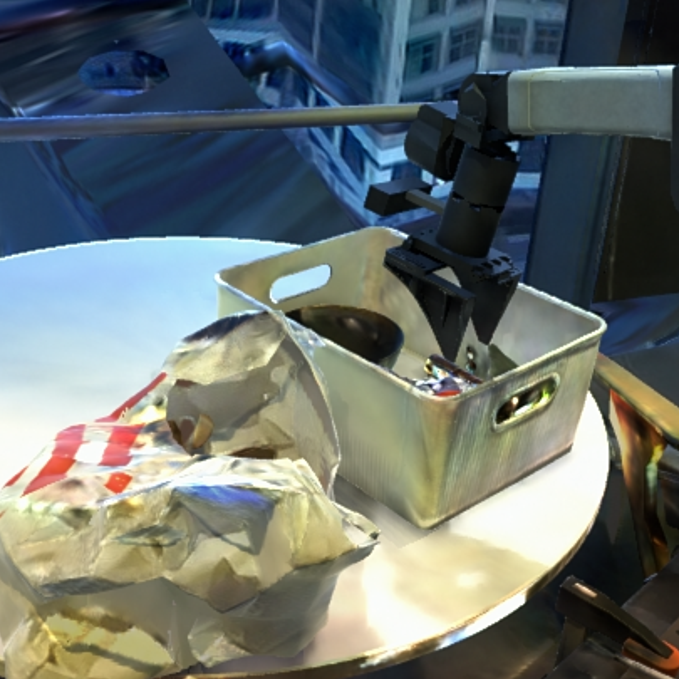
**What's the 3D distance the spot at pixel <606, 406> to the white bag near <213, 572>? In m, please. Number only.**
1.44

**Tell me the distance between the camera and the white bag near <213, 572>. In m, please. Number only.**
0.74

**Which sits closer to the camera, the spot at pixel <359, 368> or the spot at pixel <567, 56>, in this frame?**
spot at pixel <359, 368>

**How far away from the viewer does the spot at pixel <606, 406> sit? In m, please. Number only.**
2.04

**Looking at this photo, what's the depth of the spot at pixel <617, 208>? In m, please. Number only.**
2.22

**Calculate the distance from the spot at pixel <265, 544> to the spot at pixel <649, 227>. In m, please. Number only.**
1.79

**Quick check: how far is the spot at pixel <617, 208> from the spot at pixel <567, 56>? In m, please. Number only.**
0.35

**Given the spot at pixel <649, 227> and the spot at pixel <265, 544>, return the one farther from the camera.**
spot at pixel <649, 227>

